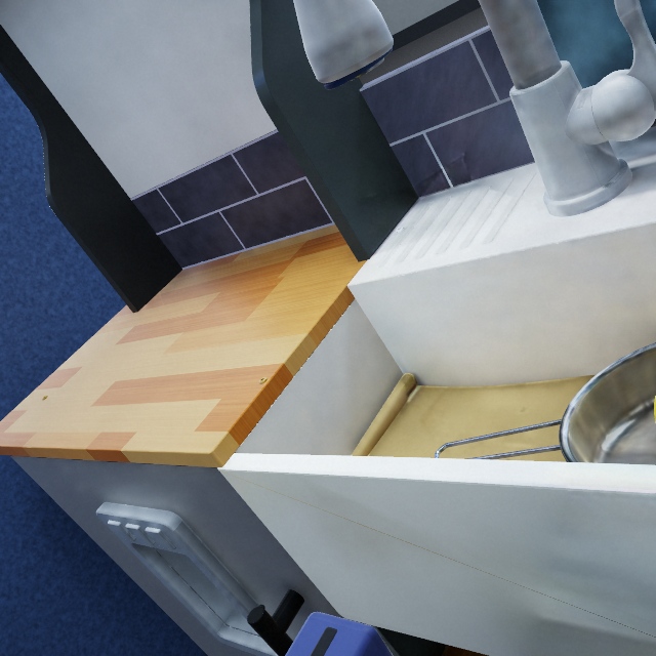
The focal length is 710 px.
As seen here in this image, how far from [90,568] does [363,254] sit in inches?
19.96

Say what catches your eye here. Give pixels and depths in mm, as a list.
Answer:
- faucet (331, 55): 284 mm

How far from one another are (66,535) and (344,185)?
51.4cm

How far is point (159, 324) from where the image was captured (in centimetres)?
67.2

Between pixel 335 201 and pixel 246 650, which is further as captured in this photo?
pixel 246 650

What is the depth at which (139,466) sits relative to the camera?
0.492 meters

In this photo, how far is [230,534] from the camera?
487 millimetres

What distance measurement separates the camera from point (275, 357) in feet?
1.517

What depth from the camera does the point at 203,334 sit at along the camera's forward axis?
0.578 metres

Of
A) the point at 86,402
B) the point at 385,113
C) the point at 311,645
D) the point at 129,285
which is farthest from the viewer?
the point at 129,285

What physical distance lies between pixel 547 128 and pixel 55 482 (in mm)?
506

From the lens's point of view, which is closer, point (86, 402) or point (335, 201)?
point (335, 201)

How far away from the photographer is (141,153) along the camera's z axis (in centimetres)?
70.1

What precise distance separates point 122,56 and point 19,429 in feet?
1.138

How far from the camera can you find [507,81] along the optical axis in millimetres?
462

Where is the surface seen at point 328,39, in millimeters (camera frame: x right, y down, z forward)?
(0, -115, 281)

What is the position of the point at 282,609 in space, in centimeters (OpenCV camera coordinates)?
(-3.1, 19.3, 48.6)

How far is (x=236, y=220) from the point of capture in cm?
69.4
